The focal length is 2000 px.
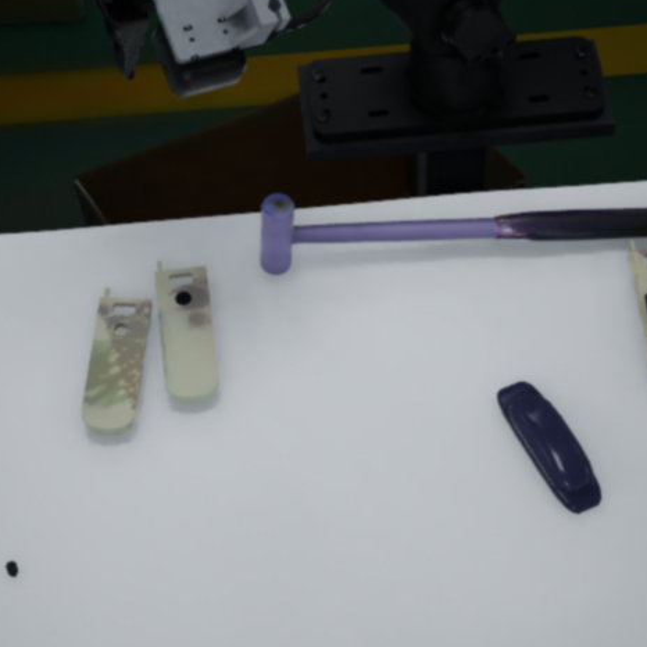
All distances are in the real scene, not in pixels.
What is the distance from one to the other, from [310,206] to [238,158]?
0.149m

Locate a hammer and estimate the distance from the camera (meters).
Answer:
[599, 229], 1.284 meters

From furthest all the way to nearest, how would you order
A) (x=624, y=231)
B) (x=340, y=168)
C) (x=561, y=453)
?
(x=340, y=168)
(x=624, y=231)
(x=561, y=453)

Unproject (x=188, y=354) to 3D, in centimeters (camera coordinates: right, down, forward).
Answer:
(-8.4, 1.9, 123.9)

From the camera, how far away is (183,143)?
2.075m

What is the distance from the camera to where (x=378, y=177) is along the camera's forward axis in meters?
2.277

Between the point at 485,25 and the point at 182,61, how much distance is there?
0.270 meters

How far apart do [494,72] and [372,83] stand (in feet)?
0.291

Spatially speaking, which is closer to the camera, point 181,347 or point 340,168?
point 181,347

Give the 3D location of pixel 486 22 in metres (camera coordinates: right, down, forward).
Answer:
(0.103, -0.189, 1.260)

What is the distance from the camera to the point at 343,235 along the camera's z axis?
50.14 inches

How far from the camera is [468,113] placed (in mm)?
1345

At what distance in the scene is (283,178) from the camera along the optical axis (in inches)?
86.49

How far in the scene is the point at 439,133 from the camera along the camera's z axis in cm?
135.9

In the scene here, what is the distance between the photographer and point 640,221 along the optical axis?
50.62 inches

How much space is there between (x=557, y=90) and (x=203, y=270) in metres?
0.282

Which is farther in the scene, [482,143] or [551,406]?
[482,143]

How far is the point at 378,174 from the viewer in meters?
2.274
